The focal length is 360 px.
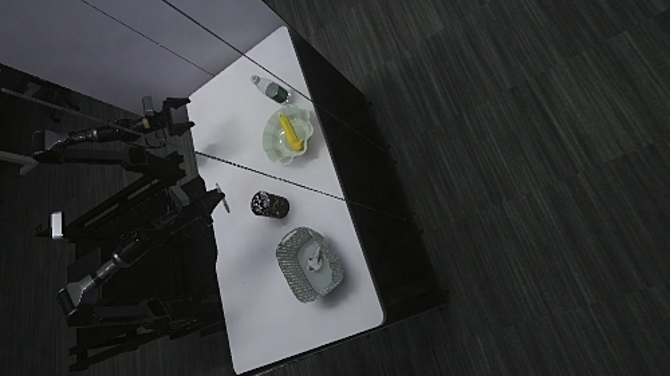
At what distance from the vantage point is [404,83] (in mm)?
1990

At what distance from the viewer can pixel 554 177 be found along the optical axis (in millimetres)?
1517

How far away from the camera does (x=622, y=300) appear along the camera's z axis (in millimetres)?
1318

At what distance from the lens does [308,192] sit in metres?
1.25

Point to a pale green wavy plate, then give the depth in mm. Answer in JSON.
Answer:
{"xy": [274, 139], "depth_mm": 1347}

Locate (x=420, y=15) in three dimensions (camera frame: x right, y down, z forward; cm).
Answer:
(48.6, -97.9, 202.1)

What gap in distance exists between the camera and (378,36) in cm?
213.9

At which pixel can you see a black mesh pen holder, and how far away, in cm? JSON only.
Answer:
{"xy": [270, 209], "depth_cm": 120.4}

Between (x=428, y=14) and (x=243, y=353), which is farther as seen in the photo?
(x=428, y=14)

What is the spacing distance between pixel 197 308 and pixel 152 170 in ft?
1.93

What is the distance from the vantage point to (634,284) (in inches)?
51.47

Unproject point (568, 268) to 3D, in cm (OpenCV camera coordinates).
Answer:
(96.4, 33.1, 142.8)

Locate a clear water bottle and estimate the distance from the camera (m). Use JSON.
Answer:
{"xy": [275, 90], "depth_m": 1.299}

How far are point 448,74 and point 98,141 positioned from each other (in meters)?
1.57

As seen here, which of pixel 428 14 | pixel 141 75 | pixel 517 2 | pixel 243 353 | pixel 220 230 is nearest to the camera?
pixel 243 353

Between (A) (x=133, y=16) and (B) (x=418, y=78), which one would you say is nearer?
(A) (x=133, y=16)

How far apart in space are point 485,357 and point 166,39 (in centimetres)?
181.8

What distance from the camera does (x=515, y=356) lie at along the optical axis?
1.47 metres

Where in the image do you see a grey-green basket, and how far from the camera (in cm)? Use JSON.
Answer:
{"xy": [319, 283], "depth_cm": 115.9}

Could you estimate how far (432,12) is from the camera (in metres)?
1.98

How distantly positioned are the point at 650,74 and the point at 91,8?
2093 mm
